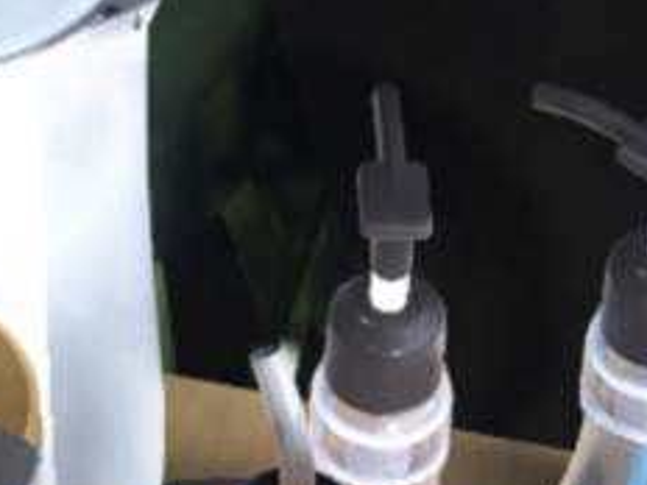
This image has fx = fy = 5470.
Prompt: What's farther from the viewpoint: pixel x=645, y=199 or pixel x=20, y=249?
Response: pixel x=645, y=199

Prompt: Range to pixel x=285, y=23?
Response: 3.20 m

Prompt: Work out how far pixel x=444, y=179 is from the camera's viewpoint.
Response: 3.12 m

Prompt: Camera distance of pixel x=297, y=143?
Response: 2.79 m

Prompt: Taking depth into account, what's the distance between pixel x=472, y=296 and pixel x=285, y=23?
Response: 0.24 m

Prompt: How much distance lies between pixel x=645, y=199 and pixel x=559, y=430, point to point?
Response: 0.18 m

